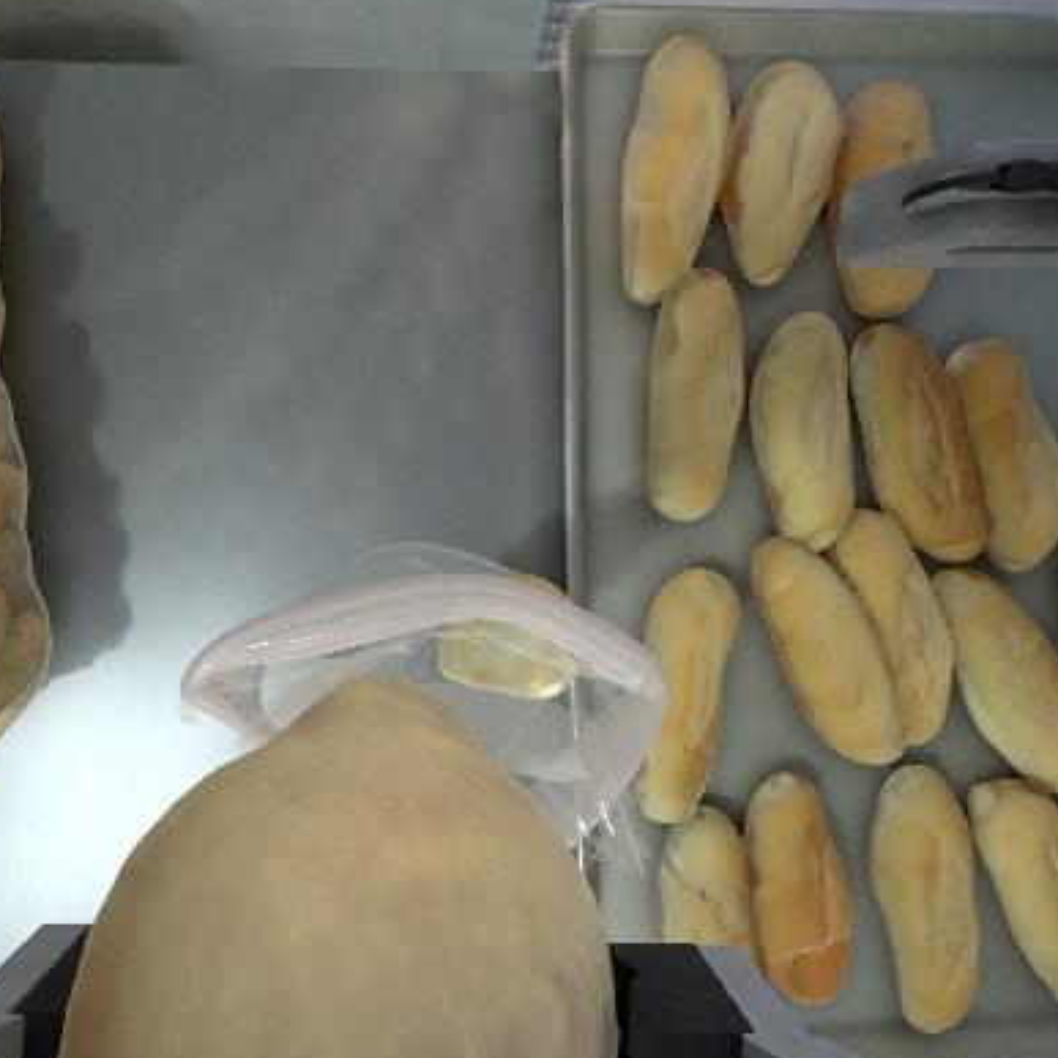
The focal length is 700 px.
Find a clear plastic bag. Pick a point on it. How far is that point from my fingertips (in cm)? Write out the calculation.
Where the fingertips would meet: at (393, 988), depth ~ 8.1 cm
Clear plastic bag: at (564, 747), depth ~ 23.9 cm
Forward = object depth - fingertip depth = 23.9 - 8.1 = 15.8 cm
Right of the fingertips ~ 4.8 cm
Down from the fingertips ~ 2.2 cm
Straight-line distance = sqrt(forward**2 + right**2 + down**2) = sqrt(15.8**2 + 4.8**2 + 2.2**2) = 16.7 cm
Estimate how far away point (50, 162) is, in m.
0.44
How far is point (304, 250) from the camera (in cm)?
45.0
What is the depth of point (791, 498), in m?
0.43
